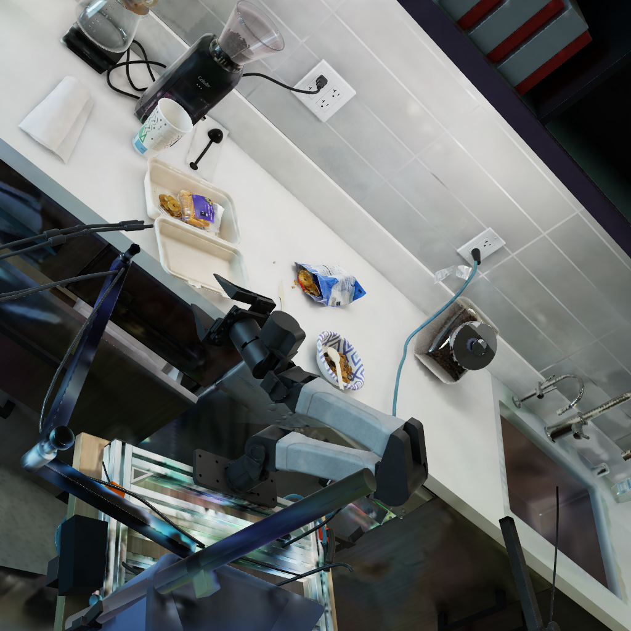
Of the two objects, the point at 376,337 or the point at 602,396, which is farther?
the point at 602,396

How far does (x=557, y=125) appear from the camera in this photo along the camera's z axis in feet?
5.633

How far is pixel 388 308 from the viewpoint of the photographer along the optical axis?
2177 millimetres

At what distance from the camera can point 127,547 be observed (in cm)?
132.0

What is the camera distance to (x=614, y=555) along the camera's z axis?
2.391 m

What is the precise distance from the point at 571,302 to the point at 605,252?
18.2 cm

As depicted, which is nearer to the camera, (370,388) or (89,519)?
(89,519)

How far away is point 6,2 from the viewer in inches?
65.15

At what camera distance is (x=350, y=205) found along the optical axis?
212.4 centimetres

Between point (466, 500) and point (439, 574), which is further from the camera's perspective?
point (439, 574)

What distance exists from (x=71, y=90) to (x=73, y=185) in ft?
0.785

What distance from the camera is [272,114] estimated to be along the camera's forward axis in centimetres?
200.0

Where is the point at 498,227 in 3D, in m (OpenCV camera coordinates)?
(0.492, -0.236, 2.137)

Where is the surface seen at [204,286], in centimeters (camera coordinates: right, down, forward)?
(-21.6, -5.6, 155.4)

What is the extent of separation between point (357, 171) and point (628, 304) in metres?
0.868

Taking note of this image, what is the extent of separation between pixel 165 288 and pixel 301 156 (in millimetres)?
614

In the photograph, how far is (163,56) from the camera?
1.917 metres
